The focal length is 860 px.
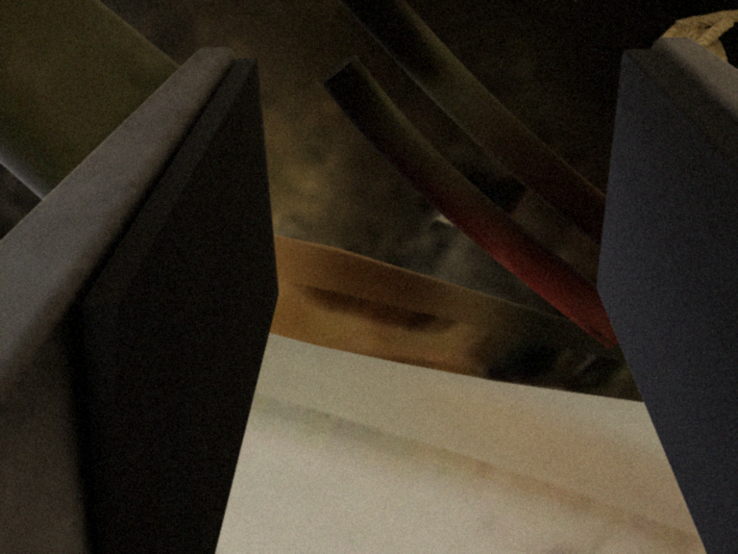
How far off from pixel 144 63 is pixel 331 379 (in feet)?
0.300

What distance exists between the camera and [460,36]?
0.802 ft

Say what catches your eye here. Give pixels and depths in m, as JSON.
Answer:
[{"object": "red handled pliers", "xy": [476, 214], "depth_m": 0.244}]

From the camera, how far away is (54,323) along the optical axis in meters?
0.042

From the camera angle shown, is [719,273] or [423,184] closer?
[719,273]

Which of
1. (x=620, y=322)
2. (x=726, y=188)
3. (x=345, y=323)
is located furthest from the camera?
(x=345, y=323)

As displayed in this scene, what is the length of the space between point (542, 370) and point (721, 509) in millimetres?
192

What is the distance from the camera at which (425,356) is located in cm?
24.4

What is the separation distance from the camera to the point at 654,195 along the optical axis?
0.077 metres

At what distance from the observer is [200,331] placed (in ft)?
0.205

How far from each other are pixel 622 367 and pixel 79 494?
0.756ft

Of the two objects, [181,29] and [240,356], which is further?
[181,29]

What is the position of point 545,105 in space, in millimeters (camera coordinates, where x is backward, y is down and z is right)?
(-250, -50, 52)

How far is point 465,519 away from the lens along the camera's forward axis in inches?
8.56

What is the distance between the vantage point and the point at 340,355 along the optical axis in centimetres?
23.8

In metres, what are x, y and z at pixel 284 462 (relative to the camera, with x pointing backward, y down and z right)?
(-0.212, 0.046, -0.021)

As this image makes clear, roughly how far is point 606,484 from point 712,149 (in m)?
0.179

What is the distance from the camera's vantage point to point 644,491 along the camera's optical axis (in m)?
0.229
